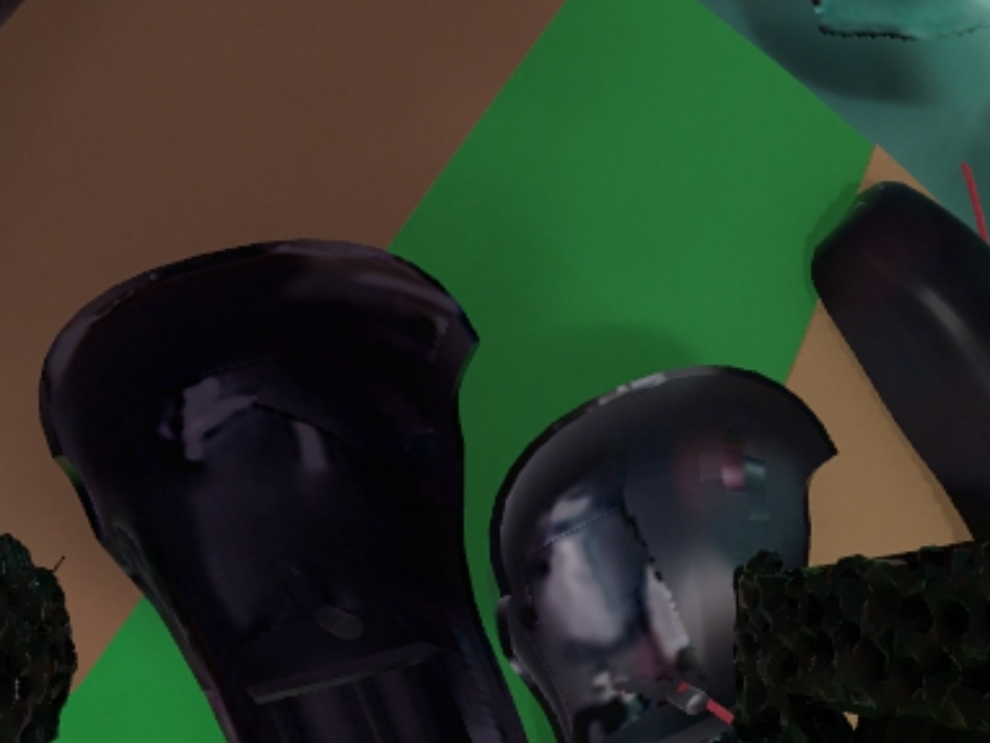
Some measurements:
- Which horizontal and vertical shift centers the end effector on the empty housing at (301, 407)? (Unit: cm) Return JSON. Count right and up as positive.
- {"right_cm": -2.0, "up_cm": 1.6}
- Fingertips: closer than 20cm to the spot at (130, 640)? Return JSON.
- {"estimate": true}
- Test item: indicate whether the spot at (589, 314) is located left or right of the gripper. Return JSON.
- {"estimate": "right"}
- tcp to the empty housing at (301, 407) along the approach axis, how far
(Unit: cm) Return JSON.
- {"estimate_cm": 7.5}
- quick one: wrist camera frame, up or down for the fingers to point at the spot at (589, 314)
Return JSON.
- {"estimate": "up"}
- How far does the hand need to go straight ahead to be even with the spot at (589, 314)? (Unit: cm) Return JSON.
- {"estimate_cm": 9.5}
